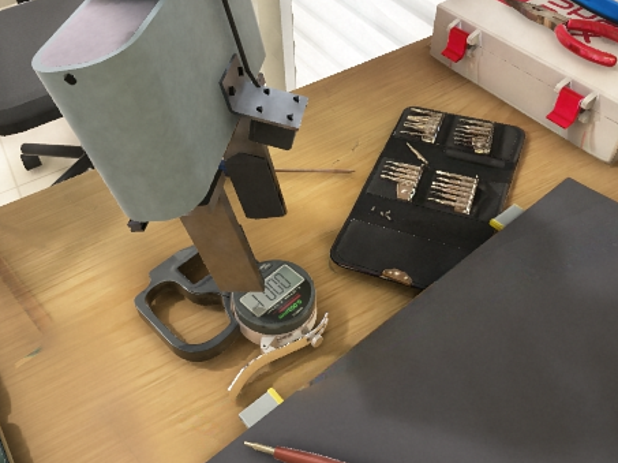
Question: For the point at <355, 146> and the dark grey digital thickness gauge at <274, 318>, which is farther from the camera?
Answer: the point at <355, 146>

Question: I want to know how far the black bit wallet at <454, 187> is from the camera. Measure in cm.
Answer: 48.5 cm

Question: Give the 3D distance separating the point at <594, 178> and the dark grey digital thickness gauge at <274, 318>. Measure in cm.
Answer: 28.7 cm

Question: If I drew a straight line from the black bit wallet at <454, 187> to the point at <420, 201>, how long would it be? Measure in cm.
Answer: 2.9 cm

